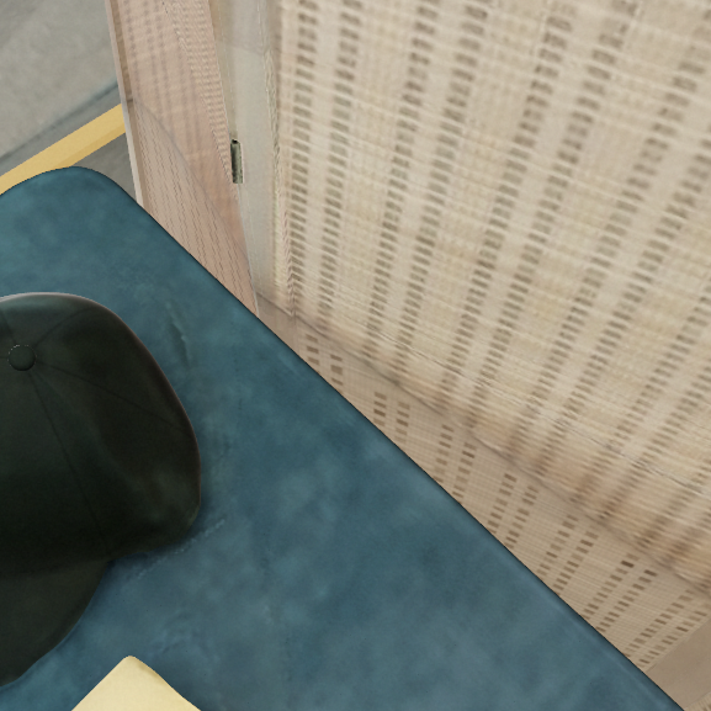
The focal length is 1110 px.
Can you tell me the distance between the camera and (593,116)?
583 mm

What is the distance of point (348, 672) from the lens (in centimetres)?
67.6

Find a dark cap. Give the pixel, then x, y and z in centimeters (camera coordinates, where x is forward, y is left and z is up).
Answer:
[68,426], at (63.4, 16.7, -4.2)

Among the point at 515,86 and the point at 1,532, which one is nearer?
the point at 515,86

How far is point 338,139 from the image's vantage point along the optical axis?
67.6cm

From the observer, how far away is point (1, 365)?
0.623 m

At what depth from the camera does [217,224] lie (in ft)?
3.371

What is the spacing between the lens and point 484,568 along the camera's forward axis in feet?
2.346

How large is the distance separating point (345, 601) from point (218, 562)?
3.35 inches

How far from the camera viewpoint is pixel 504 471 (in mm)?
939

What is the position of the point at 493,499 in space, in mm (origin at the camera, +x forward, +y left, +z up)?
(991, -121, -128)

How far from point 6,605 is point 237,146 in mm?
321

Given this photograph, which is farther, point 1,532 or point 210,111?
point 210,111

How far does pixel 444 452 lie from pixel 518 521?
10.8 cm

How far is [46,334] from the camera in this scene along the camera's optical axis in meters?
0.639

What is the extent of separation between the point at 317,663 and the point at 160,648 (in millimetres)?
98

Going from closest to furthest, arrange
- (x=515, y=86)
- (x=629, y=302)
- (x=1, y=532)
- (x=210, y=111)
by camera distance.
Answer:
1. (x=515, y=86)
2. (x=1, y=532)
3. (x=629, y=302)
4. (x=210, y=111)

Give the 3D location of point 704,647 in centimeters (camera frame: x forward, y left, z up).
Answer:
(105.9, -32.5, -27.4)
